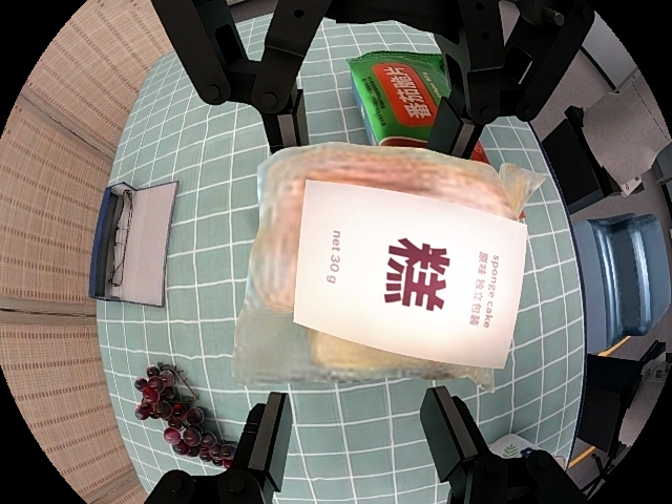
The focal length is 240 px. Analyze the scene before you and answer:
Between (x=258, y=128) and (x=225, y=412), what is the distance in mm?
331

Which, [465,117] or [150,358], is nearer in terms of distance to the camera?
[465,117]

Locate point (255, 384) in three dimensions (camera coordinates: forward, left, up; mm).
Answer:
(93, 35, -59)

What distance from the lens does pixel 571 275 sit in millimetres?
202

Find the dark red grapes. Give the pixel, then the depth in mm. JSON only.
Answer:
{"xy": [163, 410], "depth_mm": 172}

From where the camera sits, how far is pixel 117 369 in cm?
21.7

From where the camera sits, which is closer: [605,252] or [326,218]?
[326,218]

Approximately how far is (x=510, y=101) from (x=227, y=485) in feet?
0.507

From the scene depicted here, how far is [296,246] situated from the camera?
0.076m

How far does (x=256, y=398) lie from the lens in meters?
0.206

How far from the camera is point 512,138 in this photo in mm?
240

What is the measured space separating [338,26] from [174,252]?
17.83 inches

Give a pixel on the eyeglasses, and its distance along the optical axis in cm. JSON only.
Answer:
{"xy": [121, 222], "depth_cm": 24.1}

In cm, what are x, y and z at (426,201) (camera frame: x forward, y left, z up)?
(6.5, -2.6, 1.4)

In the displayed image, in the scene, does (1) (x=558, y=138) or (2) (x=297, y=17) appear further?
(1) (x=558, y=138)

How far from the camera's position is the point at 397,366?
0.322 feet

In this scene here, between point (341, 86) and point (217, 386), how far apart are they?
0.389 metres

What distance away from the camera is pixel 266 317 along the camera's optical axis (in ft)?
0.279

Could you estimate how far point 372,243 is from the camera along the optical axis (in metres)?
0.068
